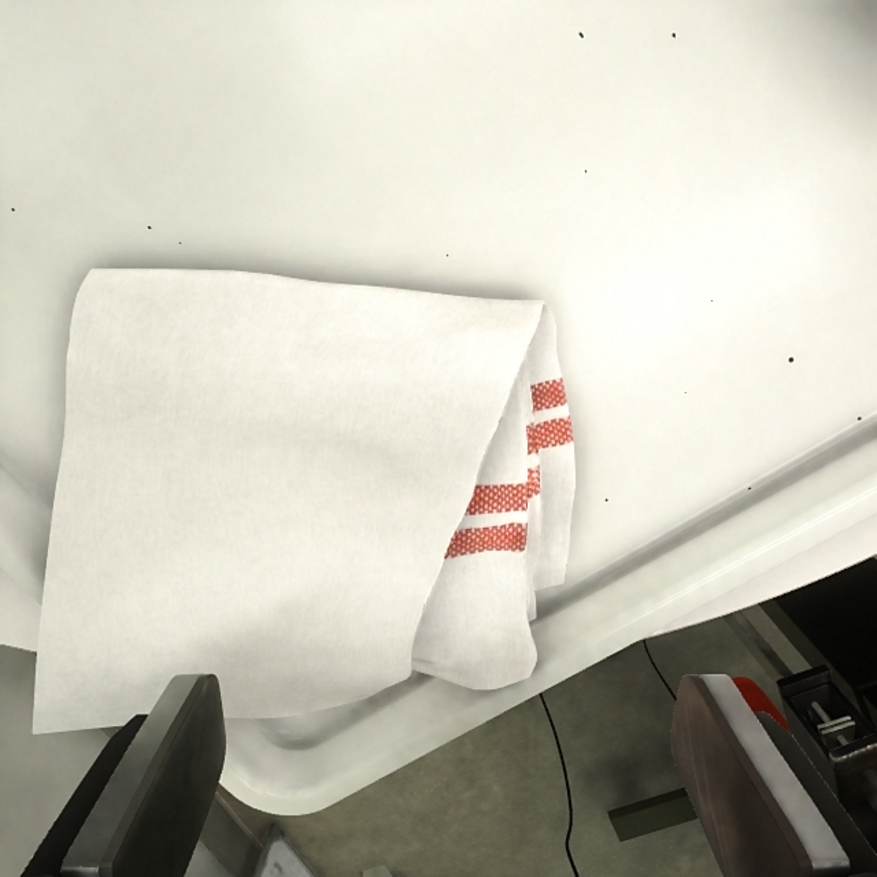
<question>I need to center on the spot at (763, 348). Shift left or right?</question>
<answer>right</answer>
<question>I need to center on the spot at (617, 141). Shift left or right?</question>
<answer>right</answer>
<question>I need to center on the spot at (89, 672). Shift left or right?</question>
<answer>left</answer>
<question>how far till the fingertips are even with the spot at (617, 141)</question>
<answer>11.0 cm</answer>
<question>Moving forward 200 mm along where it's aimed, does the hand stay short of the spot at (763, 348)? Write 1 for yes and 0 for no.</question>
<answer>0</answer>
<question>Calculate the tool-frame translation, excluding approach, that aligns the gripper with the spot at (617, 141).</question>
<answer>right 5.5 cm, up 11.1 cm</answer>
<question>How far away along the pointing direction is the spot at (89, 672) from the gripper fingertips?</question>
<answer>6.5 cm</answer>
